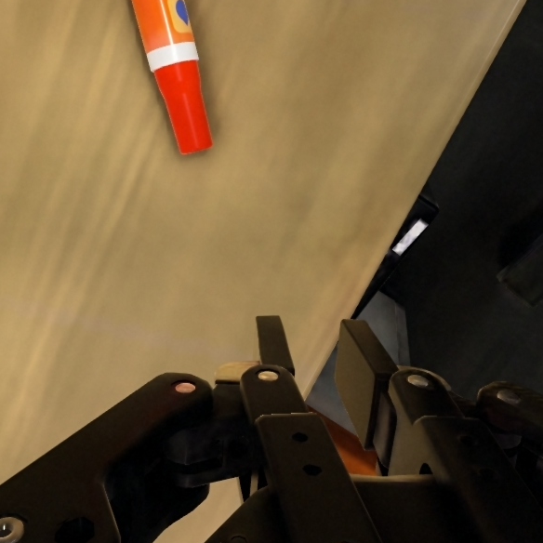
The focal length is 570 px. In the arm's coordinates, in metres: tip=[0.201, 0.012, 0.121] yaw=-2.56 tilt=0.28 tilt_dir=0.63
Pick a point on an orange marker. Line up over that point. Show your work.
Orange marker: at (156, 12)
Going straight down, the gripper lands at: (321, 302)
Gap right in the image ≈ -0.058 m
Gap up in the image ≈ 0.092 m
Image right, in the arm's axes = (cos(yaw), sin(yaw)) = (cos(-2.56), sin(-2.56)) = (-0.836, -0.549)
Image up, in the arm's axes = (-sin(yaw), cos(yaw)) = (0.549, -0.836)
Move = gap right × image right + gap up × image up = -0.058 × (-0.836, -0.549) + 0.092 × (0.549, -0.836) = (0.099, -0.045) m
New position = tip + move = (0.201, 0.012) + (0.099, -0.045) = (0.300, -0.033) m
Length of the move = √(0.099² + (-0.045)²) = 0.109 m
Already lined up (within 0.02 m)? 0.109 ≥ 0.02, so no
